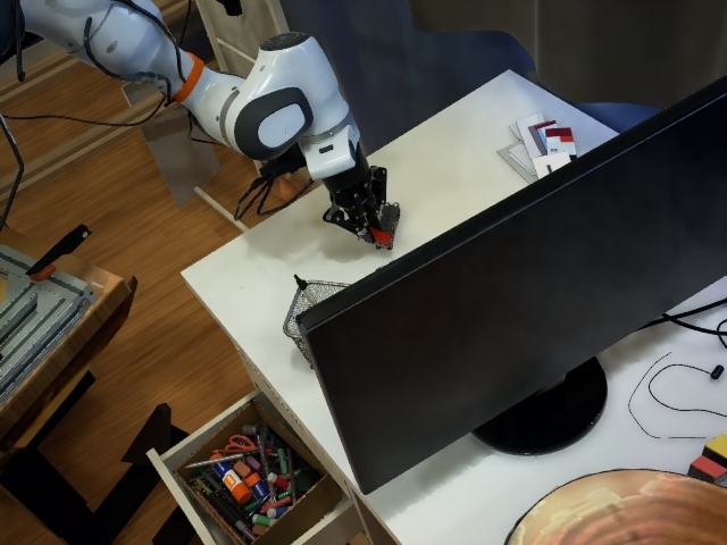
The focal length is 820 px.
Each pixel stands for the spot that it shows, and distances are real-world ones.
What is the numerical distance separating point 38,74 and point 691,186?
1.70 metres

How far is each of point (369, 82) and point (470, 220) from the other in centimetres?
154.9

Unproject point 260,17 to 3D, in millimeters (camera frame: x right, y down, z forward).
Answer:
(-232, -575, 1854)

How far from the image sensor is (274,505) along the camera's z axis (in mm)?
1424

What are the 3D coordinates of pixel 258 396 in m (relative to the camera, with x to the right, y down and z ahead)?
(-0.198, 0.234, 1.549)

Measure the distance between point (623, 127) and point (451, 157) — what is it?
31.8 centimetres

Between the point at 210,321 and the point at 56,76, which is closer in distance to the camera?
the point at 56,76

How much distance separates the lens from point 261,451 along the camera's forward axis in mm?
1484

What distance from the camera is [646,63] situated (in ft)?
3.93

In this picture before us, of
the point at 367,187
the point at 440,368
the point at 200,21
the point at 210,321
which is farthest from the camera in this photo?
the point at 200,21

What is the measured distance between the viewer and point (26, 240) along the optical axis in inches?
56.53

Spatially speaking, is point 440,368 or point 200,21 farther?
point 200,21

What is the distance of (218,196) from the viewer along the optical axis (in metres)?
2.58

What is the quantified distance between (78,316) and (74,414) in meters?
0.94

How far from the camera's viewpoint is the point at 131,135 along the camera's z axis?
2.85 m

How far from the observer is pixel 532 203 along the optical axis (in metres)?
0.78

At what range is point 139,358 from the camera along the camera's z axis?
7.266ft
